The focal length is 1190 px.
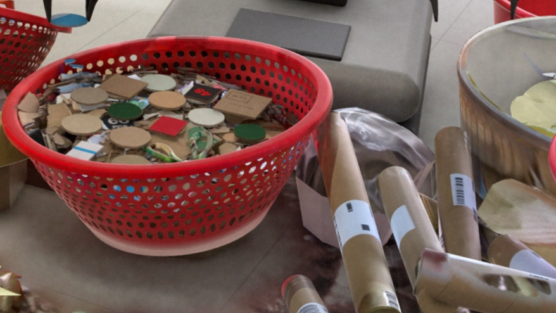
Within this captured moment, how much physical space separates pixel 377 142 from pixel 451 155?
0.114 meters

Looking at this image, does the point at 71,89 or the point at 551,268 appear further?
the point at 71,89

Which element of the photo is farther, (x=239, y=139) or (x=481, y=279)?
(x=239, y=139)

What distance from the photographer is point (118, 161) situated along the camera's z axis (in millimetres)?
1659

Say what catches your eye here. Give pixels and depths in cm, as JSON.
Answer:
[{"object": "brown square card", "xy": [228, 104], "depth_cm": 183.3}, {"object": "long cardboard tube", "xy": [450, 206], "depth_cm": 164.8}, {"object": "red basket", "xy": [299, 65], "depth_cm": 181.9}, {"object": "blue cardboard disc", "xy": [78, 19], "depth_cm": 179.2}]

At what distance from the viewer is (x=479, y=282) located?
1.400m

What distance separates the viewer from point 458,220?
1615 millimetres

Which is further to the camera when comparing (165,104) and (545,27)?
(545,27)

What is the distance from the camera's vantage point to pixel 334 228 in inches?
69.69

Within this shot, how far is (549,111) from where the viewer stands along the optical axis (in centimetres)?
206.4

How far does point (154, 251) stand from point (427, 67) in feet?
2.492

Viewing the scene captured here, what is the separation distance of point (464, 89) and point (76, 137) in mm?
603

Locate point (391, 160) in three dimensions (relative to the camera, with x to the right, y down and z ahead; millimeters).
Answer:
(169, 6, 1776)

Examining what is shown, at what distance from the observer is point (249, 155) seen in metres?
1.552

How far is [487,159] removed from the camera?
183.6cm

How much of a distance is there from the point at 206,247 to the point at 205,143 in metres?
0.156

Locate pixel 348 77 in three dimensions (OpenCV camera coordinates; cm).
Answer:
(11.5, -12.8, 193.0)

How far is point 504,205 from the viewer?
168.9 cm
